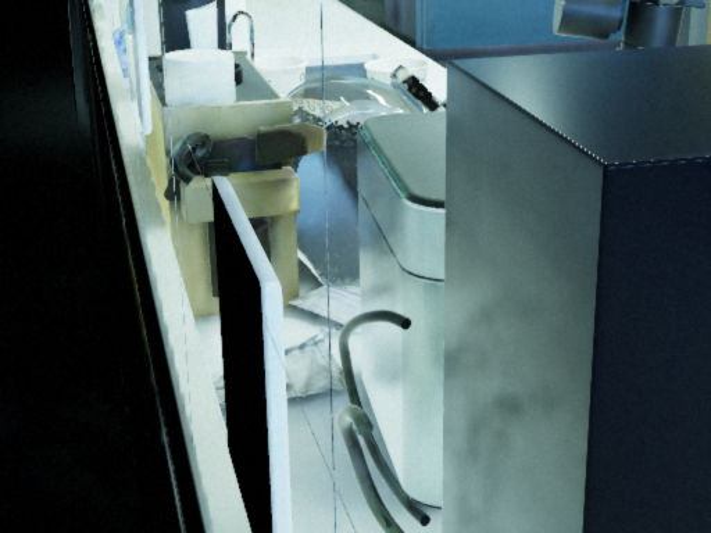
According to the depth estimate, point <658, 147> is 45 centimeters from the camera.
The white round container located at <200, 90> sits 109 centimeters from the camera.
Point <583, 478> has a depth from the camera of 48 centimeters.
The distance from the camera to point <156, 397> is 104 centimeters.
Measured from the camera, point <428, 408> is 80 centimeters away.
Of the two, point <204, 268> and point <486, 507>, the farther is point <204, 268>.
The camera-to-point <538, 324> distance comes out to 52 centimeters.
